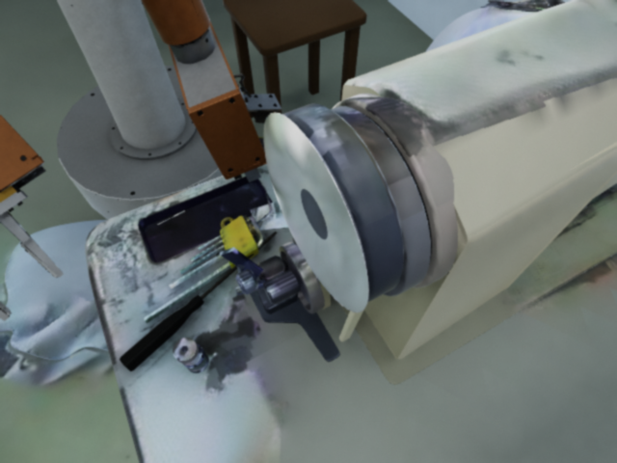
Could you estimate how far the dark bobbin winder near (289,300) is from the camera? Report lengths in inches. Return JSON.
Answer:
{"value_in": 17.3}
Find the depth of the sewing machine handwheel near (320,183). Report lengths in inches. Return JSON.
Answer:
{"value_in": 8.4}
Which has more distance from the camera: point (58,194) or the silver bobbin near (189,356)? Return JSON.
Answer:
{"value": "point (58,194)"}
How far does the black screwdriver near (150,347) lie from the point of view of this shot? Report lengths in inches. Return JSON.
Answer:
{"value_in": 16.3}
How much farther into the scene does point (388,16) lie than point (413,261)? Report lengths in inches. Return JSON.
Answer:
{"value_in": 73.7}
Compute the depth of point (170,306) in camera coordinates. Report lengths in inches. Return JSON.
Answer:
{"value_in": 17.5}
